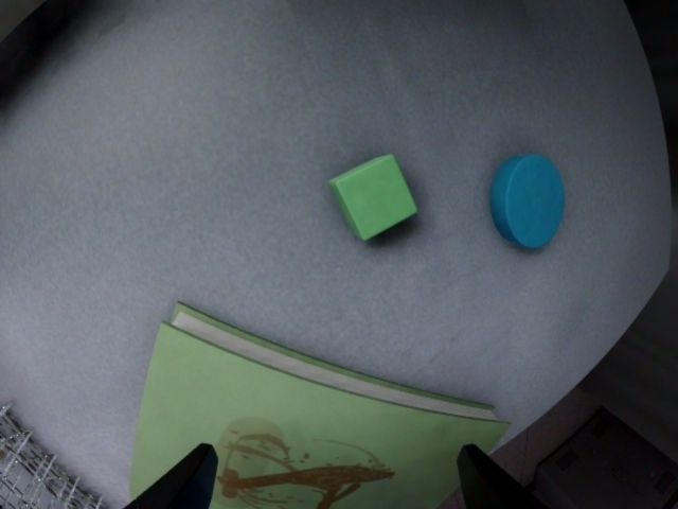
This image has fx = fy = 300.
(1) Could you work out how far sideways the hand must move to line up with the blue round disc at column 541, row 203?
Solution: 4.5 in to the right
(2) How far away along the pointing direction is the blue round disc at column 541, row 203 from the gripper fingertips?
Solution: 3.2 in
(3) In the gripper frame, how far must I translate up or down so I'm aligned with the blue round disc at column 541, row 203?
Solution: 3.1 in up
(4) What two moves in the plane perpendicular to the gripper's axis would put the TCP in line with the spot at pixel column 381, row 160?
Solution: 0.7 in to the right, 3.7 in up
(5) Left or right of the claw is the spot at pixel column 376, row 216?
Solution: Right
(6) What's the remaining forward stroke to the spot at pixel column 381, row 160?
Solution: 2.3 in
